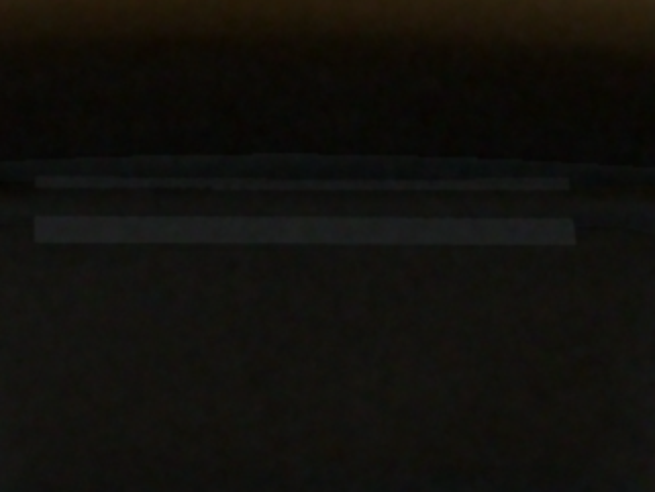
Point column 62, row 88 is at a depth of 9.4 cm.
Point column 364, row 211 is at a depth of 9.5 cm.
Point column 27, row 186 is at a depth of 9.4 cm.
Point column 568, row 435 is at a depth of 9.1 cm.
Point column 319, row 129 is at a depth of 9.5 cm.
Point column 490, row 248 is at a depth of 9.5 cm.
